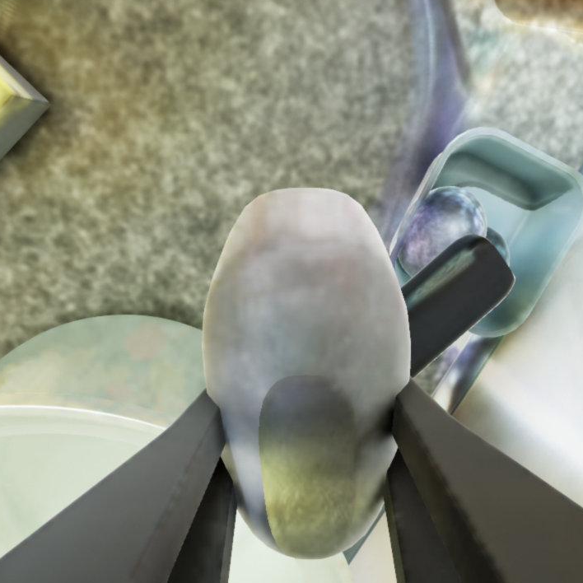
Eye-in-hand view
Taking depth into account, the spot at pixel x=286, y=82 and the spot at pixel x=36, y=261 are 192 millimetres apart.
From where the picture was taken, the spot at pixel x=1, y=484 is about 331 millimetres away.
Between the spot at pixel x=1, y=484 and the spot at pixel x=90, y=178, the distance is 223 millimetres.
The z-distance from the camera to the spot at pixel x=347, y=12 is 274 millimetres.
From the lens, the spot at pixel x=321, y=330 is about 73 millimetres away.
As far as I can tell, the spot at pixel x=286, y=82 is 282 millimetres from the camera.
